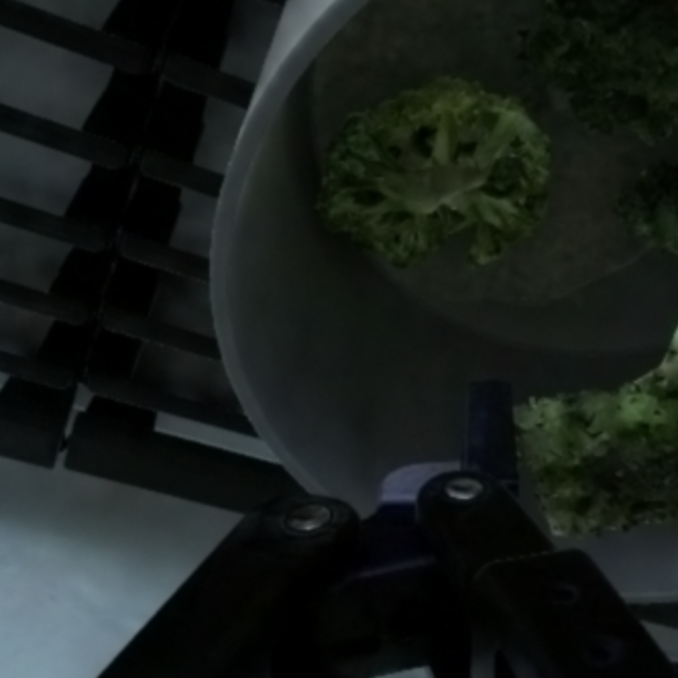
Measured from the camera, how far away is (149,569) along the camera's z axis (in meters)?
0.46

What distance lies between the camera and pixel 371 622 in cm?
11.9

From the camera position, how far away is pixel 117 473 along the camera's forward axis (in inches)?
16.54

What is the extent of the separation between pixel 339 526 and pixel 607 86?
0.16 metres

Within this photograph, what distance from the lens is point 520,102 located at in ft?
0.83

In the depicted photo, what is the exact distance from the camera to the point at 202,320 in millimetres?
445

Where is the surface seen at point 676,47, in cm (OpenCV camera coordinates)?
(7.6, -6.6, 21.5)

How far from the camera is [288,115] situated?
0.27 m

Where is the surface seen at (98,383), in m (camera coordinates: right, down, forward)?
(-0.090, 0.017, 0.387)

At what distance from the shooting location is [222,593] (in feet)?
0.34

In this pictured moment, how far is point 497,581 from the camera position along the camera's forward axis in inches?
3.78
